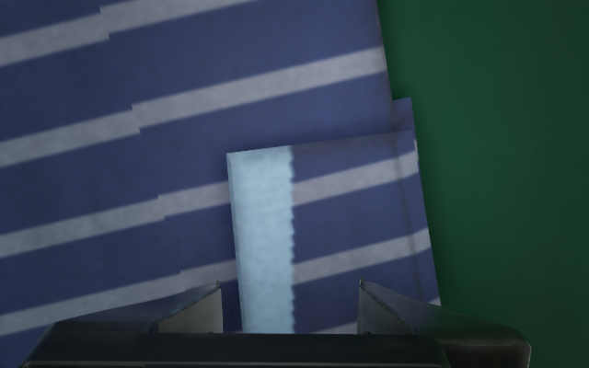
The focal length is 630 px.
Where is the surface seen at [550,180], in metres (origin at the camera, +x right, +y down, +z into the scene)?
(0.081, -0.001, 0.199)

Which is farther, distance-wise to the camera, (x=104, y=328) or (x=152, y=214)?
(x=152, y=214)

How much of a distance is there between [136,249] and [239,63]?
0.212 feet

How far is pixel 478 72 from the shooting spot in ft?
0.603

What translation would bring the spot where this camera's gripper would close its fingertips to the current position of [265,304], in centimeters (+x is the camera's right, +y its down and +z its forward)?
(-0.8, 0.3, 1.3)

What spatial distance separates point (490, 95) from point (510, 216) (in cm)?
4.2

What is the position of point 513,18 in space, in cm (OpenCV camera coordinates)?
(6.2, -4.7, 17.9)

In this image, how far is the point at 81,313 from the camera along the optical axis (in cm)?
19.6

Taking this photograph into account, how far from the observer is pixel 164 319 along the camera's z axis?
4.60 inches

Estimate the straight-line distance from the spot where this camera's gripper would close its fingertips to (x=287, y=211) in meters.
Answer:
0.027

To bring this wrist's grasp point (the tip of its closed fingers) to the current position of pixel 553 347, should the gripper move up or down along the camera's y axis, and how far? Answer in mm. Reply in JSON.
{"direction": "down", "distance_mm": 23}

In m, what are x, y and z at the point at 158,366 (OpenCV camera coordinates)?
(-0.020, 0.027, 0.094)

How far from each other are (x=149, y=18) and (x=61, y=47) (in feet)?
0.081

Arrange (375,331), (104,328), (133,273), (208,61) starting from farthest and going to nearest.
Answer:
(133,273) > (208,61) > (375,331) > (104,328)

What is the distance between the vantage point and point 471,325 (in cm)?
11.0

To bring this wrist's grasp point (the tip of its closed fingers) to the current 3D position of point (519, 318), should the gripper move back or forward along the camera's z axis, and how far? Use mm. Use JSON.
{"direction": "forward", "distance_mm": 34}

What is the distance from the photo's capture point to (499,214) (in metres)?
0.201

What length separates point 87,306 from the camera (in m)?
0.195

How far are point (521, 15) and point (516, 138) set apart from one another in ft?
0.121

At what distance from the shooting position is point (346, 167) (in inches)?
7.14

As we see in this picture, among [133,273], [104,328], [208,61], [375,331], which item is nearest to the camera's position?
[104,328]

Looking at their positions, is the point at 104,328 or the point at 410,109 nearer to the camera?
the point at 104,328

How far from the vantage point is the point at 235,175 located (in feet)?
0.587

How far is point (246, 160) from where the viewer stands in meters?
0.178

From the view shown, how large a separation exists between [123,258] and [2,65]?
65 millimetres
